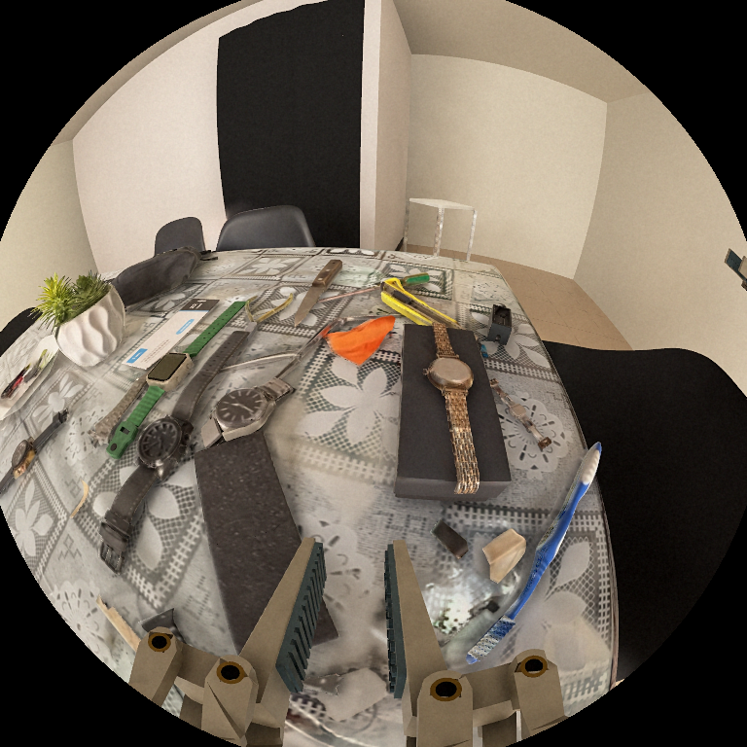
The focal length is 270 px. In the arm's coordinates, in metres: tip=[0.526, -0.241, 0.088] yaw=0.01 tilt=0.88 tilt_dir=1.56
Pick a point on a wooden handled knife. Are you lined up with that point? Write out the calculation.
Wooden handled knife: pixel (306, 303)
Spot straight below the gripper: (358, 576)
Error right in the picture ≈ -0.076 m
Error up in the picture ≈ 0.293 m
Picture right, in the arm's axes = (cos(yaw), sin(yaw)) = (cos(0.01), sin(0.01)) = (1.000, 0.010)
Picture up, in the arm's axes = (-sin(yaw), cos(yaw)) = (-0.010, 1.000)
Move = error right × picture right + error up × picture up = -0.076 × (1.000, 0.010) + 0.293 × (-0.010, 1.000) = (-0.079, 0.292) m
Target = tip + move = (0.526, -0.241) + (-0.079, 0.292) = (0.447, 0.051) m
Distance to move = √((-0.079)² + 0.292²) = 0.302 m
Lined up (within 0.02 m)? 0.302 ≥ 0.02, so no
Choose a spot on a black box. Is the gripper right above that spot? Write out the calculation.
Black box: pixel (430, 422)
Spot straight below the gripper: (358, 576)
Error right in the picture ≈ 0.043 m
Error up in the picture ≈ 0.085 m
Picture right, in the arm's axes = (cos(yaw), sin(yaw)) = (cos(0.01), sin(0.01)) = (1.000, 0.010)
Picture up, in the arm's axes = (-sin(yaw), cos(yaw)) = (-0.010, 1.000)
Move = error right × picture right + error up × picture up = 0.043 × (1.000, 0.010) + 0.085 × (-0.010, 1.000) = (0.042, 0.085) m
Target = tip + move = (0.526, -0.241) + (0.042, 0.085) = (0.568, -0.156) m
Distance to move = √(0.042² + 0.085²) = 0.095 m
Lined up (within 0.02 m)? 0.095 ≥ 0.02, so no
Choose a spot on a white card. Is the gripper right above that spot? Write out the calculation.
White card: pixel (187, 318)
Spot straight below the gripper: (358, 576)
Error right in the picture ≈ -0.256 m
Error up in the picture ≈ 0.276 m
Picture right, in the arm's axes = (cos(yaw), sin(yaw)) = (cos(0.01), sin(0.01)) = (1.000, 0.010)
Picture up, in the arm's axes = (-sin(yaw), cos(yaw)) = (-0.010, 1.000)
Move = error right × picture right + error up × picture up = -0.256 × (1.000, 0.010) + 0.276 × (-0.010, 1.000) = (-0.259, 0.273) m
Target = tip + move = (0.526, -0.241) + (-0.259, 0.273) = (0.267, 0.032) m
Distance to move = √((-0.259)² + 0.273²) = 0.376 m
Lined up (within 0.02 m)? 0.376 ≥ 0.02, so no
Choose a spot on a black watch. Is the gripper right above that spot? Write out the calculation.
Black watch: pixel (159, 447)
Spot straight below the gripper: (358, 576)
Error right in the picture ≈ -0.154 m
Error up in the picture ≈ 0.064 m
Picture right, in the arm's axes = (cos(yaw), sin(yaw)) = (cos(0.01), sin(0.01)) = (1.000, 0.010)
Picture up, in the arm's axes = (-sin(yaw), cos(yaw)) = (-0.010, 1.000)
Move = error right × picture right + error up × picture up = -0.154 × (1.000, 0.010) + 0.064 × (-0.010, 1.000) = (-0.155, 0.062) m
Target = tip + move = (0.526, -0.241) + (-0.155, 0.062) = (0.371, -0.179) m
Distance to move = √((-0.155)² + 0.062²) = 0.167 m
Lined up (within 0.02 m)? 0.167 ≥ 0.02, so no
